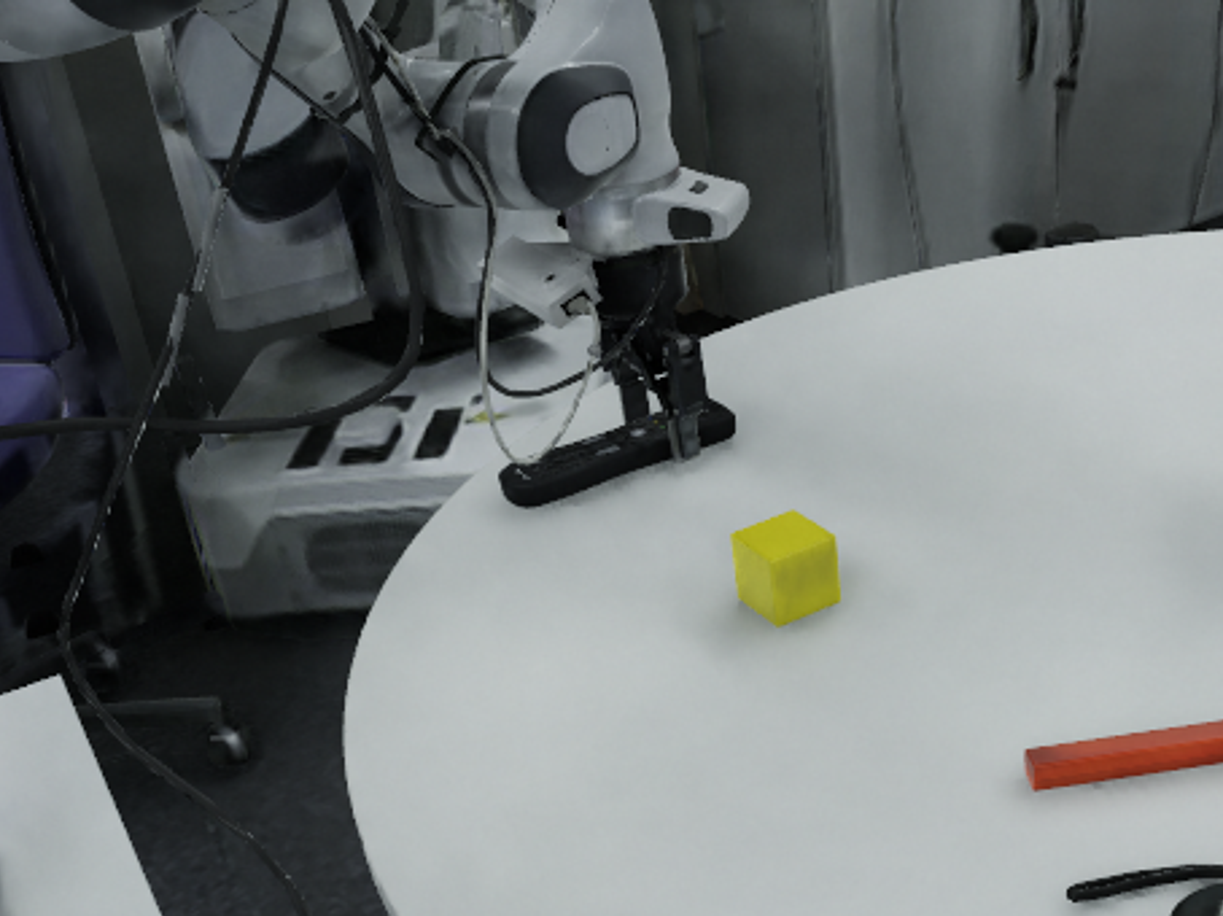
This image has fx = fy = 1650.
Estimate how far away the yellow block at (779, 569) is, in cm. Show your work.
Physical span ~ 7.4 cm
Edge pixels: (735, 587), (837, 548)
Span in pixels = sqrt((837 - 735)**2 + (587 - 548)**2) = 109 px
Depth = focal length * physical span / span in pixels = 1650 * 7.4 / 109 = 112.0 cm
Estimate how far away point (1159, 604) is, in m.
1.006
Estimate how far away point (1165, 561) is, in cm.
104.7
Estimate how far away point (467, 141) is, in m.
1.078
